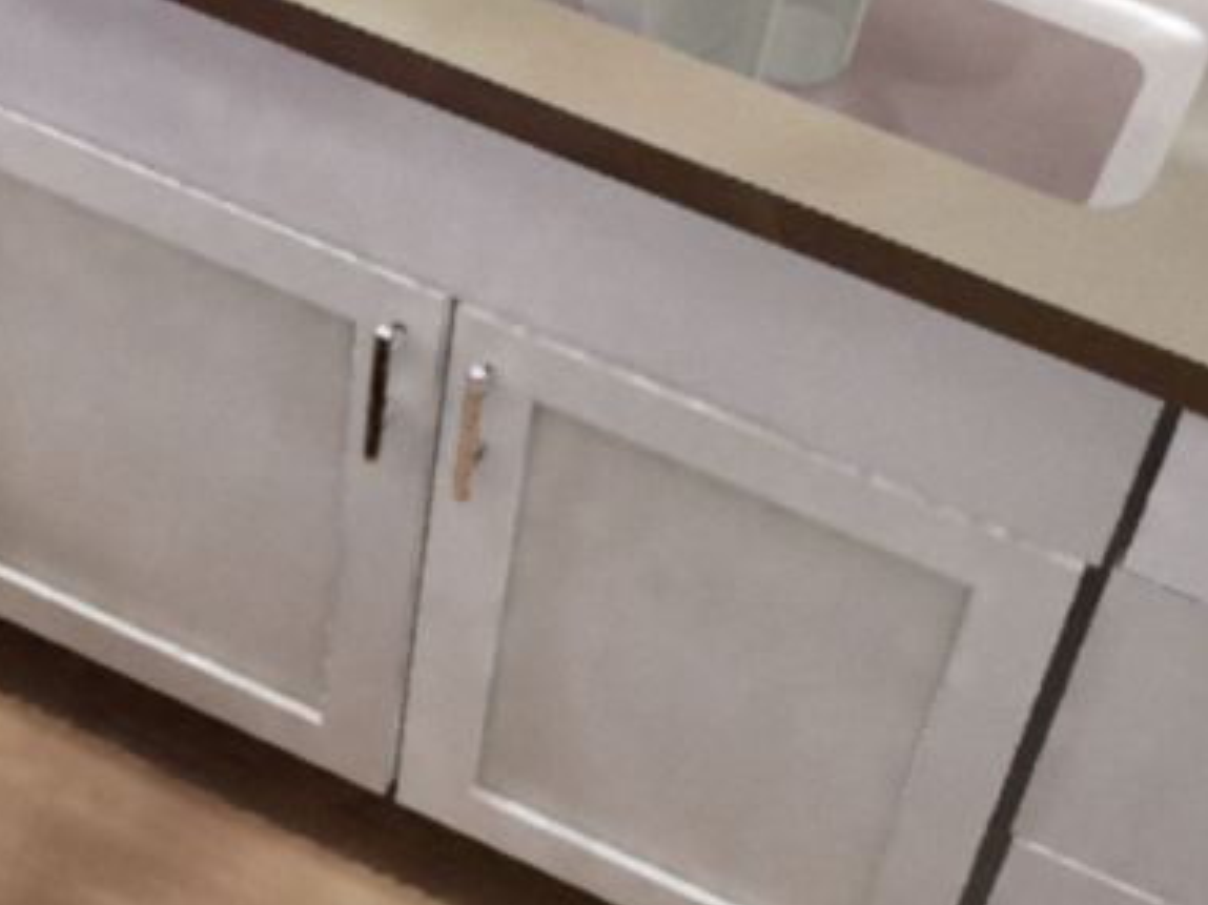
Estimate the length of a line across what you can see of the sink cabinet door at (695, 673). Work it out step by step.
True size: about 40.6 cm
Endpoints: (425, 560), (995, 799)
Apparent size = sqrt((995 - 425)^2 + (799 - 560)^2) = 618 px
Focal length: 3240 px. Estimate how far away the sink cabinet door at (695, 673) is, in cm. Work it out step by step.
Distance = focal length * true size / apparent size = 3240 * 40.6 / 618 = 212.9 cm
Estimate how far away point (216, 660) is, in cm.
243.7
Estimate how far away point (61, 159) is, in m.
2.101
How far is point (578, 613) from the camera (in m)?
2.179
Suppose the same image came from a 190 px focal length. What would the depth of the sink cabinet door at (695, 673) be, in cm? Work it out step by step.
Distance = focal length * true size / apparent size = 190 * 40.6 / 618 = 12.5 cm
